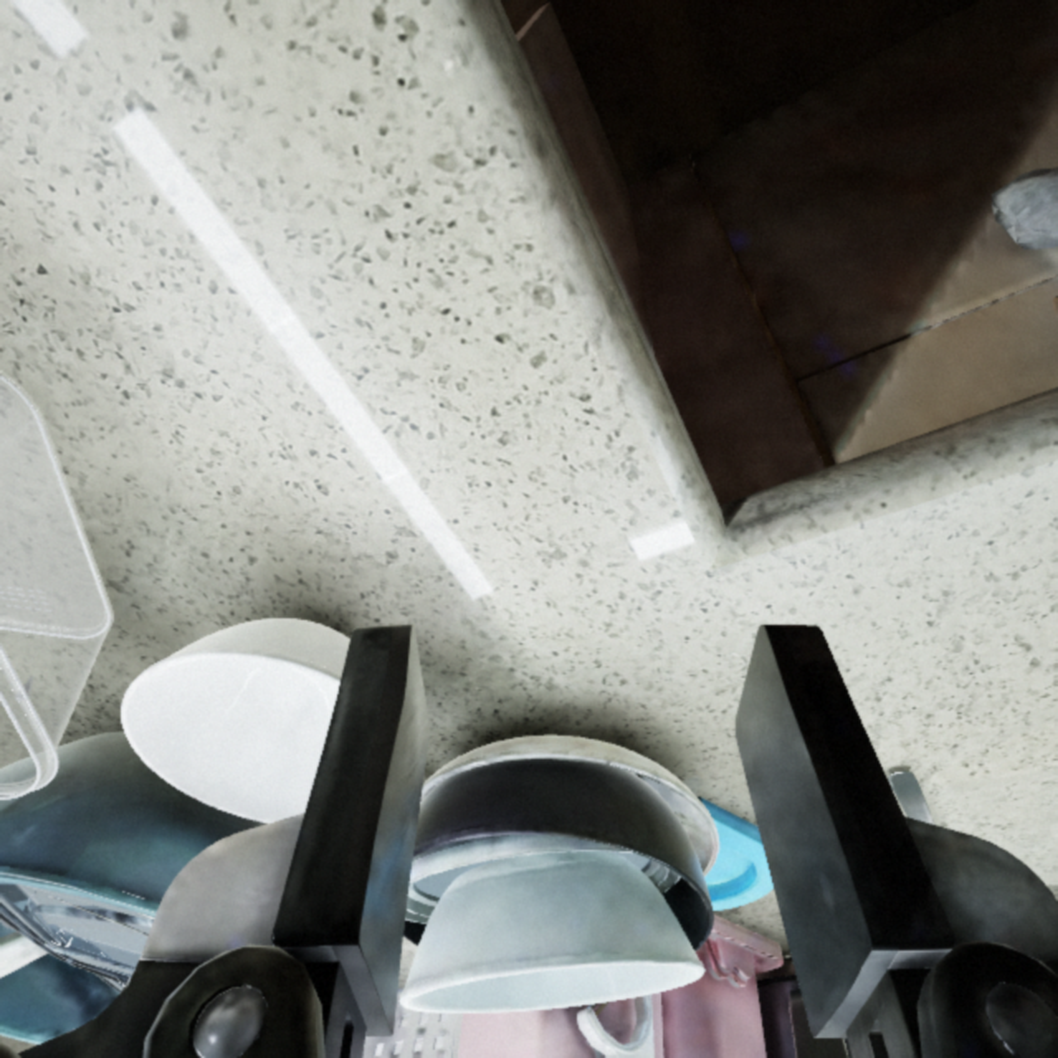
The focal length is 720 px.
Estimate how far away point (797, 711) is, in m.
0.076
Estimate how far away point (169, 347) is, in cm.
26.1
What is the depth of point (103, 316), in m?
0.255
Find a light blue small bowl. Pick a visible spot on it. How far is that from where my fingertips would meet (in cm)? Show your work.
Where the fingertips would meet: pixel (581, 665), depth ≈ 9.6 cm
Light blue small bowl: pixel (538, 918), depth ≈ 31.5 cm
Forward = object depth − fingertip depth = 31.5 − 9.6 = 21.9 cm
Right of the fingertips ≈ -0.3 cm
Down from the fingertips ≈ 15.3 cm
Distance = √(forward² + right² + down²) = √(21.9² + (-0.3)² + 15.3²) = 26.7 cm
